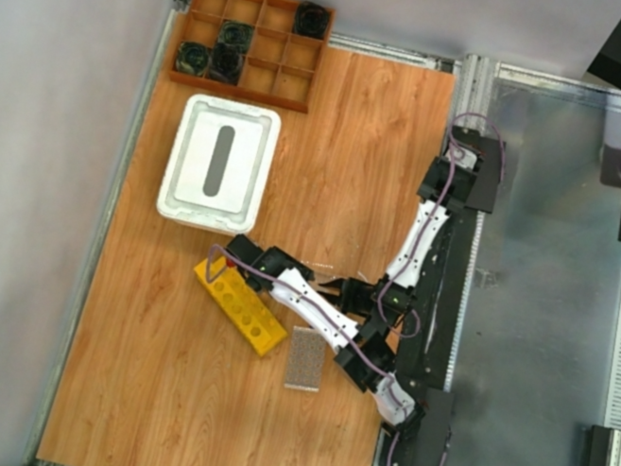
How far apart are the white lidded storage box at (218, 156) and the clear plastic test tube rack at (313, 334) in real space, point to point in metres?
0.44m
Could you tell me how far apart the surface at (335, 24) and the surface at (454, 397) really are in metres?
0.97m
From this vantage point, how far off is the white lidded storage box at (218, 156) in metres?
1.94m
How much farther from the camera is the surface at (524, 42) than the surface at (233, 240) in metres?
0.38m
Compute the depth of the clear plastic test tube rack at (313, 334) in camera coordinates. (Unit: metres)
1.97m
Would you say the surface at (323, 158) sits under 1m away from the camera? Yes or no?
no
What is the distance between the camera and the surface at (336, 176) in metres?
2.10m
